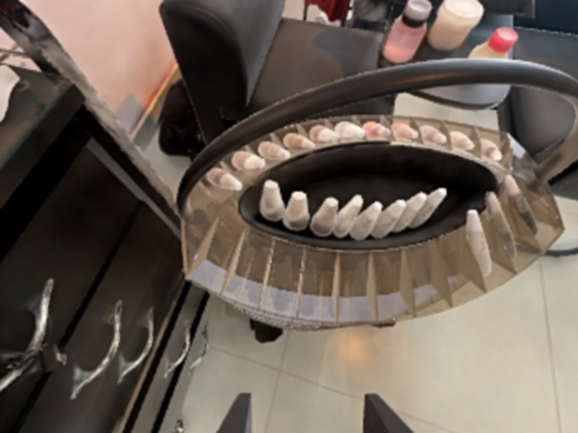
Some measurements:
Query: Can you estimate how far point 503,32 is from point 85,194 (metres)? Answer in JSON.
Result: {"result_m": 0.725}
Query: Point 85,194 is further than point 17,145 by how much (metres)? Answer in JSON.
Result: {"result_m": 0.104}
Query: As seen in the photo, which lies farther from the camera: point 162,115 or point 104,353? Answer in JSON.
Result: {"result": "point 162,115"}
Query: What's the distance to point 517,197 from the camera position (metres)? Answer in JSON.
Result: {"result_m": 0.362}
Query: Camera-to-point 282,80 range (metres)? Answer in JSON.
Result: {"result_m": 0.828}
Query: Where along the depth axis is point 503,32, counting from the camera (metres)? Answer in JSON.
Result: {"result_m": 0.533}
